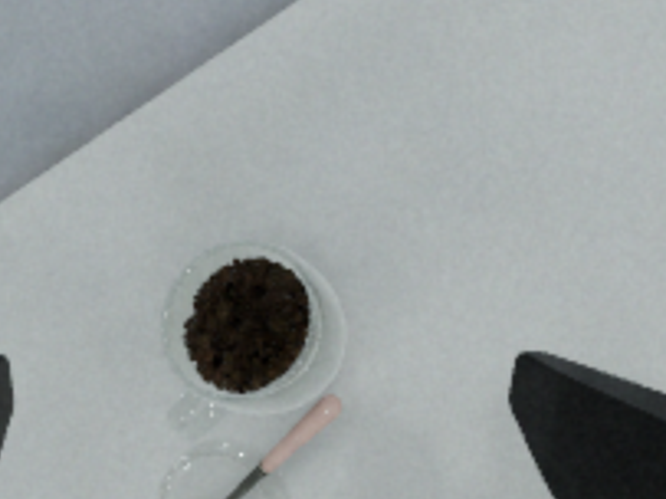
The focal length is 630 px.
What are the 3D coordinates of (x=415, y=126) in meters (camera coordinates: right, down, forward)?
(0.041, -0.076, 0.431)

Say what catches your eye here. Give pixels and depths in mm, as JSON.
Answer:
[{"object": "clear coffee cup", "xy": [280, 395], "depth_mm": 315}, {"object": "clear disc", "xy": [185, 487], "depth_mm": 380}]

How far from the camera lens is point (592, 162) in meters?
0.397

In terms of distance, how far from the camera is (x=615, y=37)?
420mm

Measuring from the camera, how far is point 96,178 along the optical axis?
482 millimetres

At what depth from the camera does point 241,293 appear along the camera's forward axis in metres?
0.340

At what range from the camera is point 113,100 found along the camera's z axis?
1.623 feet

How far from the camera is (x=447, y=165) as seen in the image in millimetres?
416

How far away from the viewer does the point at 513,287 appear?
1.255ft

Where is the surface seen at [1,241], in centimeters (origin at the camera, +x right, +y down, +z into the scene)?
(-28.7, -0.6, 48.6)

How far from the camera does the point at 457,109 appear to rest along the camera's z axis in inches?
16.84
